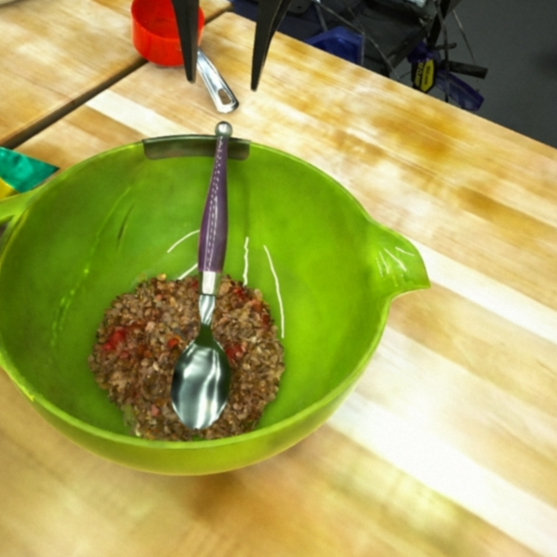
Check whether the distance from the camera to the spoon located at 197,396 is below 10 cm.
Nope.
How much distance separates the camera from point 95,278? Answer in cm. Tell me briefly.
35.1 cm, roughly.
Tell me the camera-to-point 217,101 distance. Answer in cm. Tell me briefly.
50.1 cm or so.
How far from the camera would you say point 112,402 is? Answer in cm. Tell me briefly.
It's about 31.8 cm away.
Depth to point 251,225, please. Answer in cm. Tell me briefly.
37.4 cm, roughly.
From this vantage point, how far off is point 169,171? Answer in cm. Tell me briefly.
Close to 35.5 cm.
